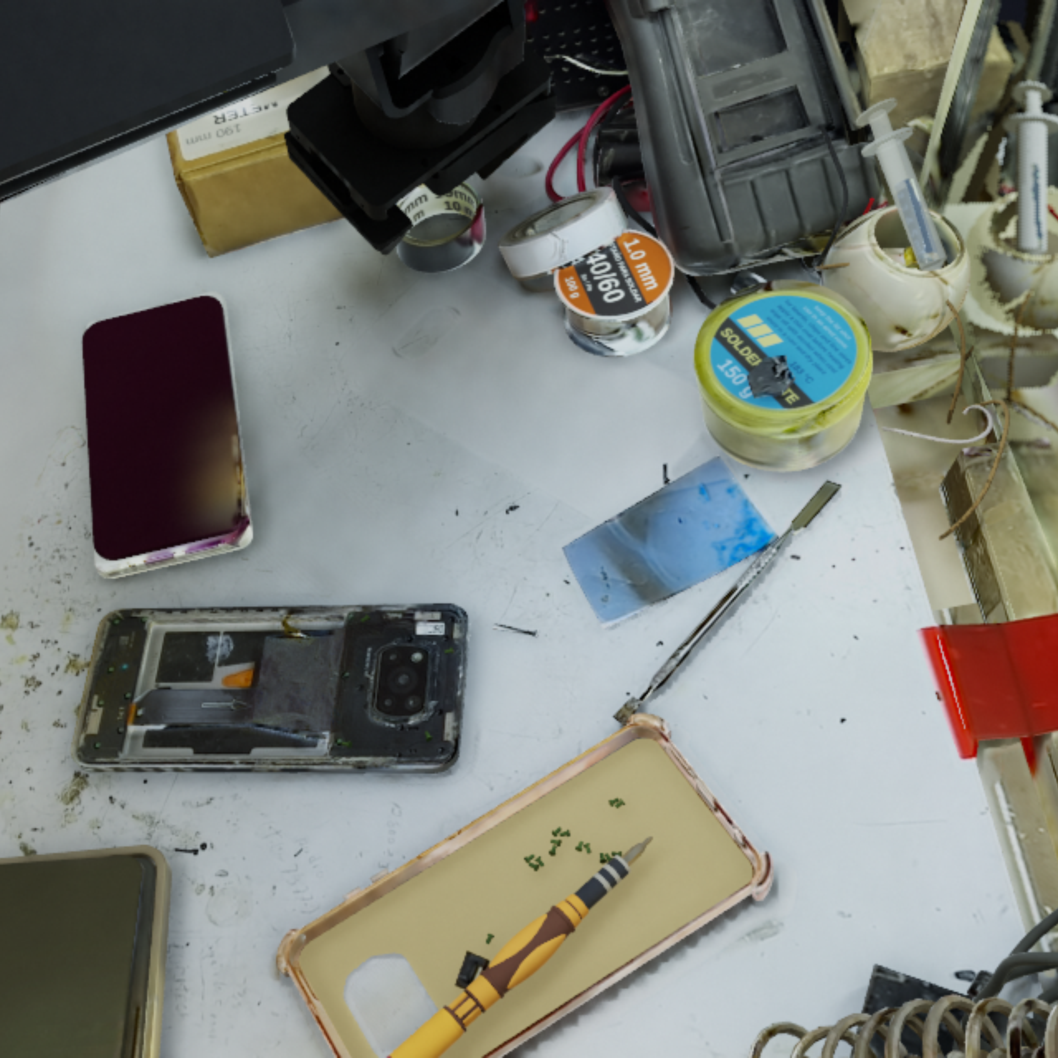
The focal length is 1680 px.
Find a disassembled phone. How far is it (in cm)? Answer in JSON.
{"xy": [151, 700], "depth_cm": 71.2}
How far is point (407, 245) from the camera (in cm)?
81.8
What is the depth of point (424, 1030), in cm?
60.3
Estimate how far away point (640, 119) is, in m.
0.758
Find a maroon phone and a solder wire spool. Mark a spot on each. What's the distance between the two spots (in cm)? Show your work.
Maroon phone: pixel (142, 506), depth: about 76.3 cm
Solder wire spool: pixel (610, 295), depth: about 76.3 cm
Offset in the image plane: about 23.4 cm
Depth offset = 76.3 - 76.3 = 0.0 cm
Total distance = sqrt(offset in the image plane^2 + depth offset^2) = sqrt(23.4^2 + 0.0^2) = 23.4 cm
